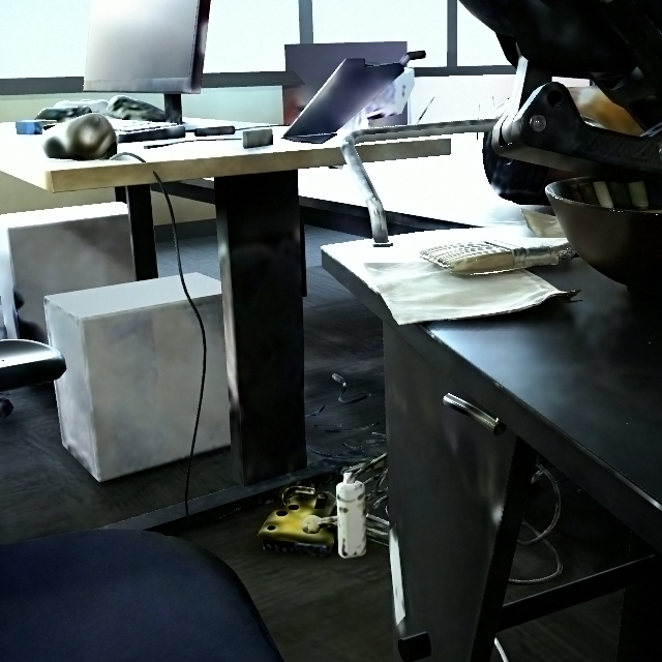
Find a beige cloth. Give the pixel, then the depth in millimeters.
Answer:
(434,283), 545 millimeters

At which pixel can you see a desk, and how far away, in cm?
[279, 431], 180.0 cm

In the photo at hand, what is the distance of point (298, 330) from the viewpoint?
176.6 centimetres

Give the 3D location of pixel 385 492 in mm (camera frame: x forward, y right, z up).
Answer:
(1806, 115, -342)

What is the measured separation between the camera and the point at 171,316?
1.881 meters

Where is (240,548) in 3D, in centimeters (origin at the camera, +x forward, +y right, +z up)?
(160.9, -17.0, -40.9)

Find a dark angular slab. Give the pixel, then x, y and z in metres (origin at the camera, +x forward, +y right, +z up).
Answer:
(361,86), at (1.635, 0.058, 0.467)

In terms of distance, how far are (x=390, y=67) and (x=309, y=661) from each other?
107.7 cm

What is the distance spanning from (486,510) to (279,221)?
1189mm

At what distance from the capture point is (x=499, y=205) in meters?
1.808

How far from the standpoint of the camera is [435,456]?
0.656 metres

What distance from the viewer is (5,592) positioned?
664 millimetres

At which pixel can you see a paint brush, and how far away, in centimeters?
[548, 252], 58.3 centimeters

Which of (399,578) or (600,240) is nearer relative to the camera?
(600,240)

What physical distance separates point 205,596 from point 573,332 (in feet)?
1.194

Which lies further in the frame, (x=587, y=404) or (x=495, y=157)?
(x=495, y=157)

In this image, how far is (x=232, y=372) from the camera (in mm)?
1731

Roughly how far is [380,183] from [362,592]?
1124mm

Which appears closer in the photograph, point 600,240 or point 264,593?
point 600,240

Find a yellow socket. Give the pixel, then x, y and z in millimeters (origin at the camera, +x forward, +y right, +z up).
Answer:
(290, 535), at (1579, -75, -377)

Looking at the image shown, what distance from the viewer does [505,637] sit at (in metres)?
1.335

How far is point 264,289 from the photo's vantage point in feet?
5.574
